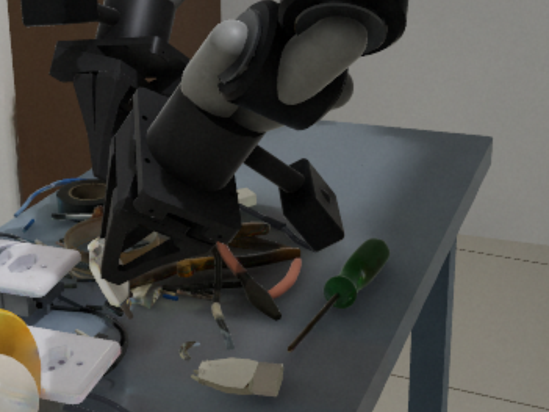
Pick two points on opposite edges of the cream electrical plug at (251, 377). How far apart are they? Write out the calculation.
Real span ~ 6.1 cm
Endpoints: (198, 372), (282, 380)
Apparent span = sqrt((282 - 198)**2 + (380 - 372)**2) = 84 px
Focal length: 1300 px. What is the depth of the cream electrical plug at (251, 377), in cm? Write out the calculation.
Depth = focal length * real span / apparent span = 1300 * 6.1 / 84 = 94.4 cm
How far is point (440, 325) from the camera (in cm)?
139.7
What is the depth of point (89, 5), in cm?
94.0
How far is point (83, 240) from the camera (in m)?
1.159
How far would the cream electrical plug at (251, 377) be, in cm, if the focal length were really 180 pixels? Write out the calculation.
Depth = focal length * real span / apparent span = 180 * 6.1 / 84 = 13.1 cm
